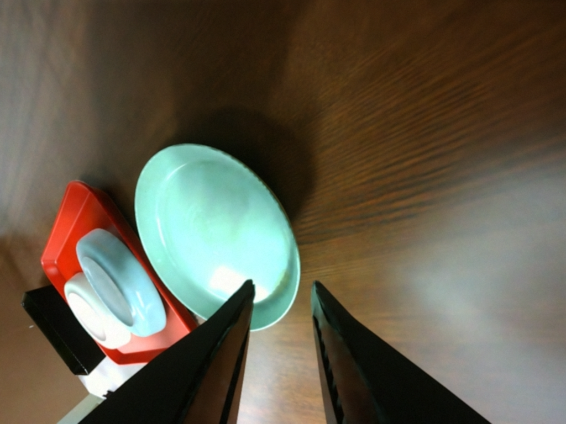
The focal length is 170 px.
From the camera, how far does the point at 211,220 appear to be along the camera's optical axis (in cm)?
16.7

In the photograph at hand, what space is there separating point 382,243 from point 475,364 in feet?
0.36

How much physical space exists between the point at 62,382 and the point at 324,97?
1427 millimetres

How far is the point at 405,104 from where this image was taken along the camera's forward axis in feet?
0.30

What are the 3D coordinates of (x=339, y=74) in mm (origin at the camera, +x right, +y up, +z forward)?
(34, 82, 100)

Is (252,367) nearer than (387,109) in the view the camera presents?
No

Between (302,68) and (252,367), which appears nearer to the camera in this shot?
(302,68)

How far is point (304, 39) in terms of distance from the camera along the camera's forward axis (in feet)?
0.33

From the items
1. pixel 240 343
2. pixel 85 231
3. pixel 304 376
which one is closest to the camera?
pixel 240 343

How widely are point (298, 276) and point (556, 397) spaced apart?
0.18 m

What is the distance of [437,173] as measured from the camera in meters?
0.10

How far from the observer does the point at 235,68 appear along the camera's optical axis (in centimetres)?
12.1

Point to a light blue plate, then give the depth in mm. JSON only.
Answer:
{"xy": [135, 298], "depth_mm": 206}

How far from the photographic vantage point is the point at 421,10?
0.266ft

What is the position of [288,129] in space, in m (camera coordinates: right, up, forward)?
(0.004, 0.059, 0.120)

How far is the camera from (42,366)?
2.317 feet

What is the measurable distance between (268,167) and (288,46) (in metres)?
0.08

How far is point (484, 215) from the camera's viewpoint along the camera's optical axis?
0.310ft

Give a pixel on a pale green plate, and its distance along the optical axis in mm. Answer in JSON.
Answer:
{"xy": [194, 203], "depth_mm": 169}
